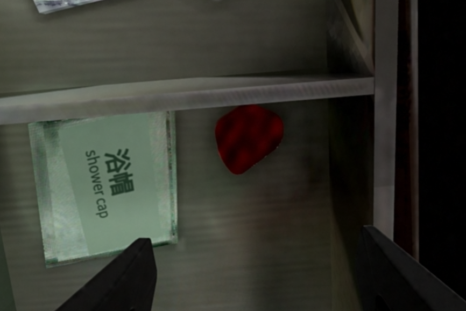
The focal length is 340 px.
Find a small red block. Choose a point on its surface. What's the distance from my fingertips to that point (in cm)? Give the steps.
Where the fingertips would meet: pixel (255, 250), depth ≈ 8.5 cm
Small red block: pixel (236, 139), depth ≈ 20.0 cm
Forward = object depth − fingertip depth = 20.0 − 8.5 = 11.5 cm
Right of the fingertips ≈ -1.2 cm
Down from the fingertips ≈ -2.0 cm
Straight-line distance = √(forward² + right² + down²) = √(11.5² + (-1.2)² + (-2.0)²) = 11.7 cm
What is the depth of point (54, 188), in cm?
20.5
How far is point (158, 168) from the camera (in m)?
0.207
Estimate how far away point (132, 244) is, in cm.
7.8
